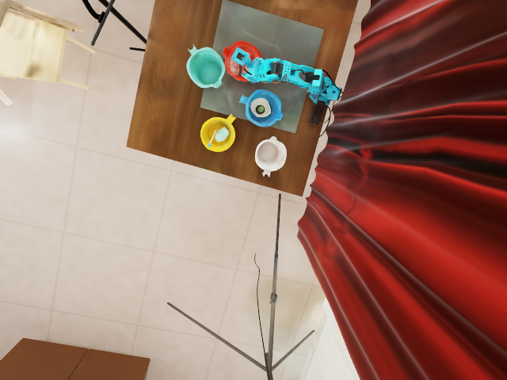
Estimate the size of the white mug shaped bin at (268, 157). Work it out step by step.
True size ~ 12.4 cm
Edge pixels: (256, 163), (285, 147)
Size in the image = sqrt((285 - 256)**2 + (163 - 147)**2) = 33 px
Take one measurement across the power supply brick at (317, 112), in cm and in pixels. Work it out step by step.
True size ~ 9.5 cm
Edge pixels: (314, 124), (321, 100)
Size in the image = sqrt((321 - 314)**2 + (124 - 100)**2) = 25 px
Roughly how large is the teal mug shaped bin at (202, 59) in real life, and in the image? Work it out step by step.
True size ~ 13.2 cm
Edge pixels: (203, 87), (207, 47)
Size in the image = sqrt((207 - 203)**2 + (87 - 47)**2) = 40 px
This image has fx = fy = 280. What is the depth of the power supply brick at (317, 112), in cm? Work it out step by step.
Depth = focal length * true size / size in the image = 280 * 9.5 / 25 = 106.4 cm
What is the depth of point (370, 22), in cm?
163.9
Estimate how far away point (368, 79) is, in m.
1.499
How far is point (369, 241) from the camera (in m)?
1.124
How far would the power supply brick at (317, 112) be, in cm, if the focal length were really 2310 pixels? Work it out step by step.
Depth = focal length * true size / size in the image = 2310 * 9.5 / 25 = 877.8 cm
